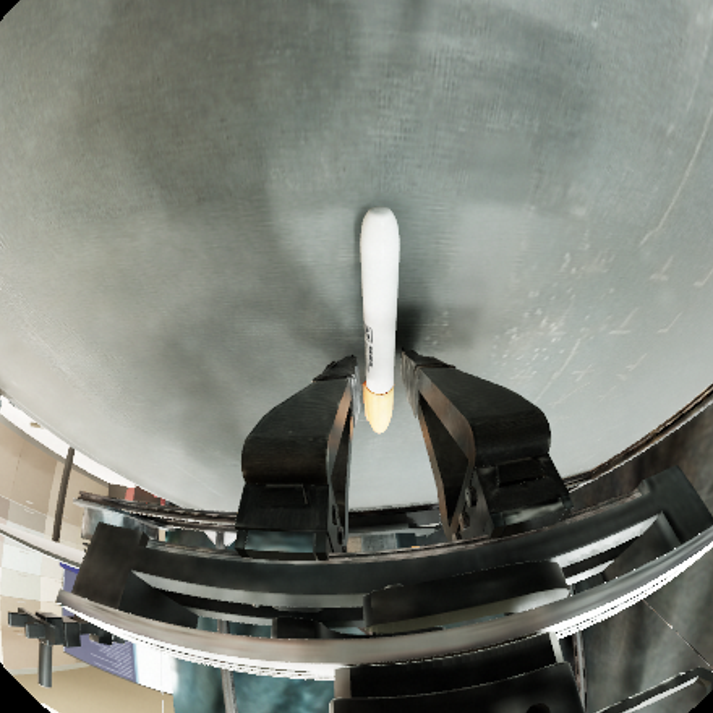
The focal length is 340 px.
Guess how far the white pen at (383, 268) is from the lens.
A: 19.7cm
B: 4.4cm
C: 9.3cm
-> C
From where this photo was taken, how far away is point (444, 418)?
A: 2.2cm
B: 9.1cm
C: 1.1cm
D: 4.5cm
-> B
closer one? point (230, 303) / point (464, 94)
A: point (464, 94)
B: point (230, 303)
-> A
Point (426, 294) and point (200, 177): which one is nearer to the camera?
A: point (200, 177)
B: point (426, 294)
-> A
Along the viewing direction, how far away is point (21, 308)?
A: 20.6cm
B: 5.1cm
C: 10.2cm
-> C
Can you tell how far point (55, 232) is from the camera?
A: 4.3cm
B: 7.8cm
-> B
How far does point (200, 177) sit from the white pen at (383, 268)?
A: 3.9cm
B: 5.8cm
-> B
